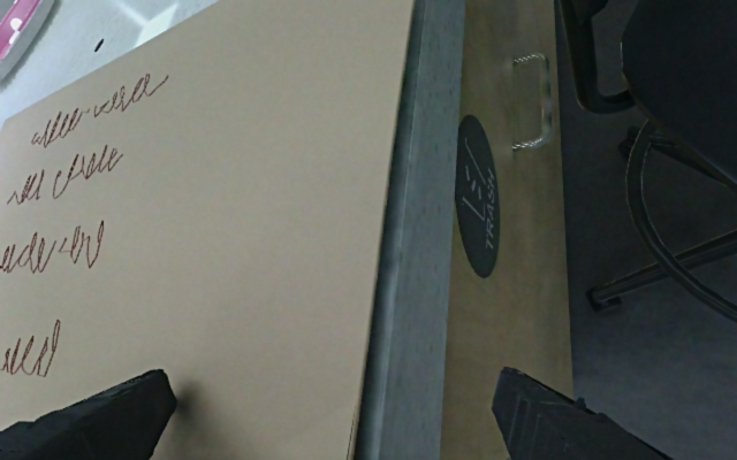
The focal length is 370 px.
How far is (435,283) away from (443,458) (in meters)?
0.100

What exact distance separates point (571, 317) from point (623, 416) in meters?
0.209

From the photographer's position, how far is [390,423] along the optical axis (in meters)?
0.074

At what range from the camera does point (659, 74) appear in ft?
1.229

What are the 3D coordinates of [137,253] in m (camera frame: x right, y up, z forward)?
(-0.069, -0.007, 0.111)

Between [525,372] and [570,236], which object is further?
[570,236]

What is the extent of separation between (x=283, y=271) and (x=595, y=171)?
41.58 inches

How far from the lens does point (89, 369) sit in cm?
10.5

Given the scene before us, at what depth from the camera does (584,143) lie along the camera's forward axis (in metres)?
0.984

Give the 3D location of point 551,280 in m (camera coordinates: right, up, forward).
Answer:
(0.260, -0.071, 0.533)

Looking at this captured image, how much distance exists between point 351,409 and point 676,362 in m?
0.938

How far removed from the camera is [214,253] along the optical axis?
95 millimetres

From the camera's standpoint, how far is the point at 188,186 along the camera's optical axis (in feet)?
0.359

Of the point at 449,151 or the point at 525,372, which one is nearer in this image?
the point at 449,151

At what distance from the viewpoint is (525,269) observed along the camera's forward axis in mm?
358

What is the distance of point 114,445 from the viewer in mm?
66

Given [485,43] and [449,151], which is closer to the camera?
[449,151]

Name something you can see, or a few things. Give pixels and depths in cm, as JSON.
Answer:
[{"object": "black seat", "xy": [658, 70], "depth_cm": 37.7}]
